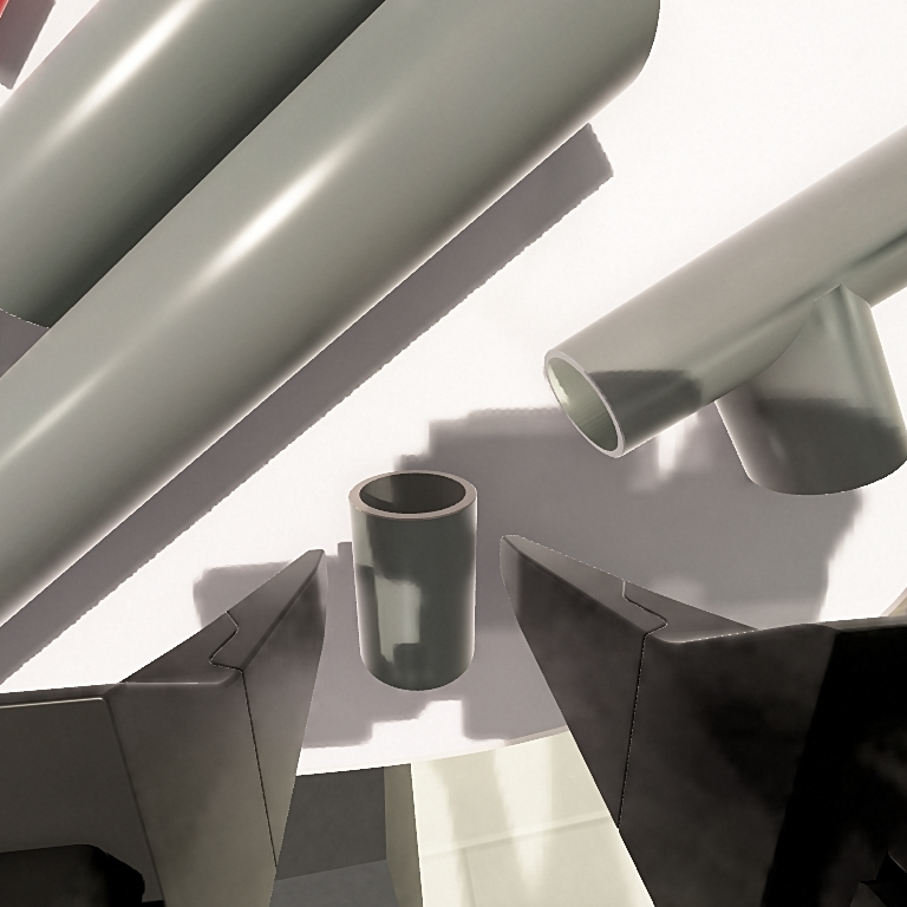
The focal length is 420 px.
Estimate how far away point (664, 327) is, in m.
0.083
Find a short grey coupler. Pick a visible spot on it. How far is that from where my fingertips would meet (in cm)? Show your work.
Where the fingertips would meet: pixel (414, 563), depth ≈ 10.9 cm
Short grey coupler: pixel (413, 566), depth ≈ 9.0 cm
Ahead = object depth − fingertip depth = 9.0 − 10.9 = -1.9 cm
Right of the fingertips ≈ -0.1 cm
Down from the fingertips ≈ -0.4 cm
Total distance = √(ahead² + right² + down²) = √((-1.9)² + (-0.1)² + (-0.4)²) = 1.9 cm
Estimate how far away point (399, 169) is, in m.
0.065
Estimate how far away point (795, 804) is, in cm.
4.1
